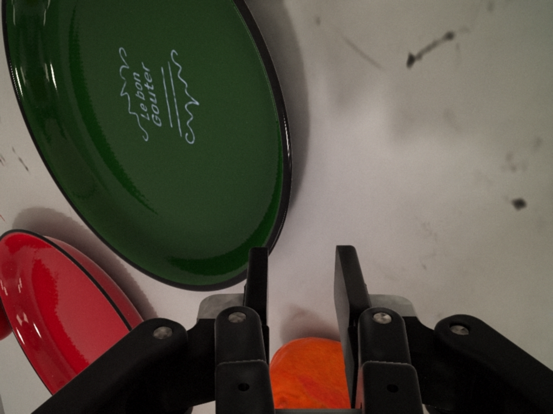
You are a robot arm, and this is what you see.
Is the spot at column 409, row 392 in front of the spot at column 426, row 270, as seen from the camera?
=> yes
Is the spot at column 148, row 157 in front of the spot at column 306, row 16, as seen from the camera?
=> no
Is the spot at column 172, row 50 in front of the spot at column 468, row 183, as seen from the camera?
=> no
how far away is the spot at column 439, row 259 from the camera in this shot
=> 0.255m
